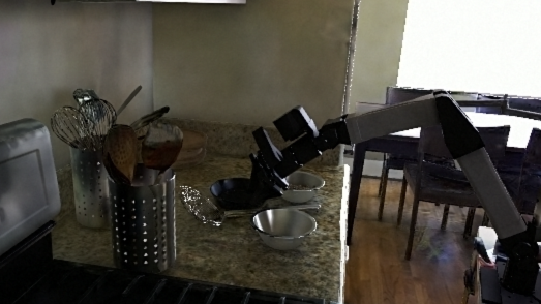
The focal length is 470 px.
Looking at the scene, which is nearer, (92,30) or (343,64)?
(92,30)

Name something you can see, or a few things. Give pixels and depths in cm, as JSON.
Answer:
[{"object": "dark brown wooden utensil", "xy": [116, 174], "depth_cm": 80.9}, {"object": "dish", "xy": [292, 229], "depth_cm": 103.6}, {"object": "black stovetop", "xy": [90, 273], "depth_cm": 81.4}, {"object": "chair", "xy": [440, 190], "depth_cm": 261.8}]

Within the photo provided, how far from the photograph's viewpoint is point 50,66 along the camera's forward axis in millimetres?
997

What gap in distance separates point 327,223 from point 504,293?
39.3 centimetres

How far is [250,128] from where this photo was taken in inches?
59.21

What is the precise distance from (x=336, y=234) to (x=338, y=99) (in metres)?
0.529

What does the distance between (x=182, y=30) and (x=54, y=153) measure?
2.033ft

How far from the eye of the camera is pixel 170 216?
84.9cm

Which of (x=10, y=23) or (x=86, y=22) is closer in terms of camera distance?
(x=10, y=23)

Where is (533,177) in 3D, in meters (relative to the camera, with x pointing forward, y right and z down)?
(2.443, 1.352, 0.131)

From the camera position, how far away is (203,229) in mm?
1038

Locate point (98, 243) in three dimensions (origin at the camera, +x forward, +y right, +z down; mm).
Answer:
(952, -354, 188)

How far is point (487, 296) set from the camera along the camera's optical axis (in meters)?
0.986

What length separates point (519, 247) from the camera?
0.950 m

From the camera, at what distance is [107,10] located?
47.54 inches

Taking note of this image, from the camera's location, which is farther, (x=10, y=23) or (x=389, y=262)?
(x=389, y=262)

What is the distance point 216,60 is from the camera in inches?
58.30

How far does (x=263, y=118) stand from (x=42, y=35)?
2.363ft
